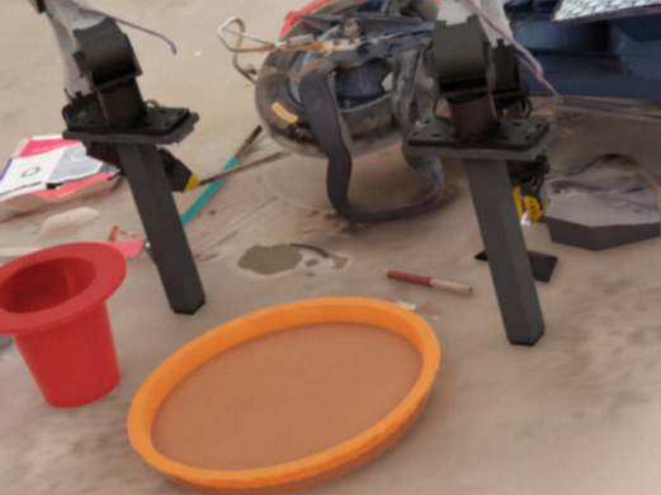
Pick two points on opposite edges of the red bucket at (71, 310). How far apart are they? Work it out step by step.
Physical size ≈ 25.8 cm
Opposite edges: (63, 244), (63, 408)
Apparent size = 408 - 244 = 164 px
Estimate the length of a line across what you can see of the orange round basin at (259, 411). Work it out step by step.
Physical size ≈ 45.6 cm
Opposite edges: (134, 449), (438, 347)
Apparent size = √((438 - 134)² + (449 - 347)²) = 321 px
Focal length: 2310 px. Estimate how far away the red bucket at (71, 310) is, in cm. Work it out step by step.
Depth = focal length × physical size / apparent size = 2310 × 25.8 / 164 = 363.4 cm
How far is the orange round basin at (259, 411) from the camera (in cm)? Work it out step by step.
Depth = focal length × physical size / apparent size = 2310 × 45.6 / 321 = 328.1 cm
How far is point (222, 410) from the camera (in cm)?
335.2
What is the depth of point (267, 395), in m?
3.359
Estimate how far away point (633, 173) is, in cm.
366.7
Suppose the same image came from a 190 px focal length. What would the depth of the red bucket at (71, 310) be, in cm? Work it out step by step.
Depth = focal length × physical size / apparent size = 190 × 25.8 / 164 = 29.9 cm
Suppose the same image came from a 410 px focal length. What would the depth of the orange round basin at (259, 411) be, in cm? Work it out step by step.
Depth = focal length × physical size / apparent size = 410 × 45.6 / 321 = 58.2 cm
